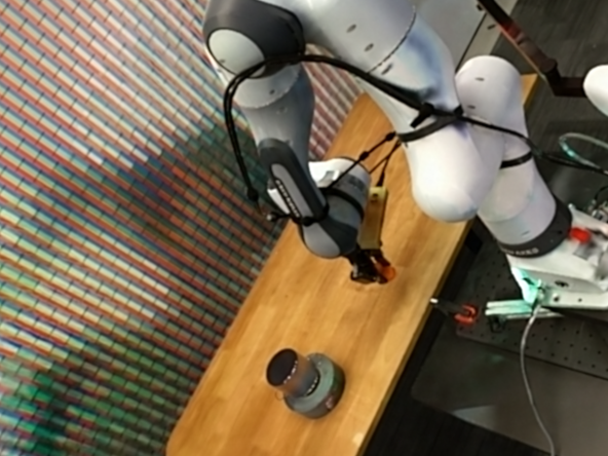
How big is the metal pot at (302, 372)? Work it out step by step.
Physical span ≈ 11.1 cm
Opposite edges: (266, 370), (316, 380)
Apparent span = √((316 − 266)² + (380 − 370)²) = 51 px
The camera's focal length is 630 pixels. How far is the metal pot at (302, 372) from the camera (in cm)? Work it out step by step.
Distance = focal length × physical span ÷ apparent span = 630 × 11.1 ÷ 51 = 137.1 cm
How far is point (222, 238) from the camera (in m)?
1.898
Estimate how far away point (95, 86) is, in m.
1.588
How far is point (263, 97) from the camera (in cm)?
86.4
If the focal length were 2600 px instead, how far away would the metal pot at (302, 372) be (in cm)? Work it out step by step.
Distance = focal length × physical span ÷ apparent span = 2600 × 11.1 ÷ 51 = 565.9 cm
